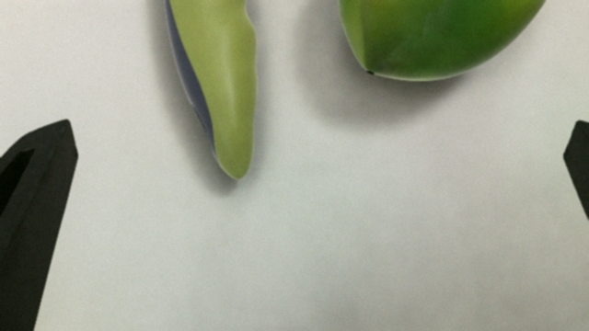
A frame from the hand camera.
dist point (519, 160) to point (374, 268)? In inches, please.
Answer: 2.6
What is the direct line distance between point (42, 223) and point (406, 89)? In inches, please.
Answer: 6.3
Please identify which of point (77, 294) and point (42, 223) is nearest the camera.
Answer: point (42, 223)
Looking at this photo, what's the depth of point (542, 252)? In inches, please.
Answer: 9.0
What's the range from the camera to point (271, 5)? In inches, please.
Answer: 9.4
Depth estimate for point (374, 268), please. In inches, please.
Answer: 8.9
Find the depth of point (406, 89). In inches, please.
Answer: 9.3
